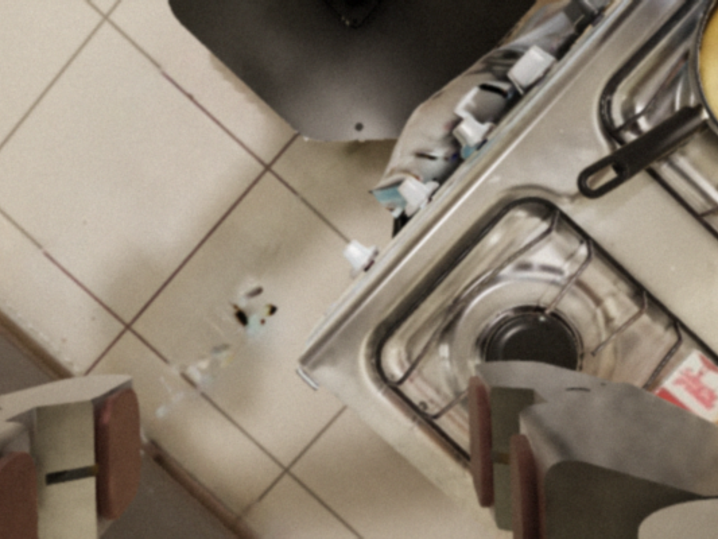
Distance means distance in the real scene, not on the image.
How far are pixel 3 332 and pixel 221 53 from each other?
2.029 ft

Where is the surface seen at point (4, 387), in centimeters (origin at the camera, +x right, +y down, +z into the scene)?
(-55.8, 18.6, 102.2)

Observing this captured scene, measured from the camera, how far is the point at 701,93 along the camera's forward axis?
409 mm

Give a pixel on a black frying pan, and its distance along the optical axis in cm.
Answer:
(679, 132), 39.7 cm

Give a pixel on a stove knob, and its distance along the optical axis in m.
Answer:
[352, 254], 0.526 m

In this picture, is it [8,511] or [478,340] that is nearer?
[8,511]

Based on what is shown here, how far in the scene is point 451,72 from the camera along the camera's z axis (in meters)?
0.99

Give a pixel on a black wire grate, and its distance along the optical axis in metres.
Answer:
(451, 267), 0.485 metres

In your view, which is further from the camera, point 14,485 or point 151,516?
point 151,516

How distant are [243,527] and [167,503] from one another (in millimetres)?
281

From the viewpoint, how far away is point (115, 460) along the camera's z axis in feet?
0.52

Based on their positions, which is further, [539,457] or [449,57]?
[449,57]

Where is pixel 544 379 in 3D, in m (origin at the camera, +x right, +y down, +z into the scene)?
(0.045, 0.027, 0.159)

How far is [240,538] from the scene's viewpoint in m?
1.30

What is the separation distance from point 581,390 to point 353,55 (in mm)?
927

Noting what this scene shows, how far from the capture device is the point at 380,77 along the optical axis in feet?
3.26

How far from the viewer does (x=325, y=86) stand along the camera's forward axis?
1.00m

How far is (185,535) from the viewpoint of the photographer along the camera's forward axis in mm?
1069

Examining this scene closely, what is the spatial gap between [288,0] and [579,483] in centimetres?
101.3

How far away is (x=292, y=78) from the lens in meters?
1.00
